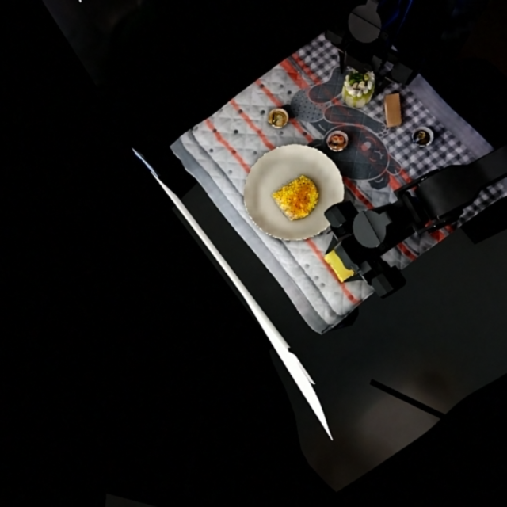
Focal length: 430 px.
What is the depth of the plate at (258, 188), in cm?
87.8
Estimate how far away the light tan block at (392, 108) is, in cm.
92.9
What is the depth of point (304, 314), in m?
0.85
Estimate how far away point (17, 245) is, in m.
0.59
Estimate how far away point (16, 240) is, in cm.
58.8
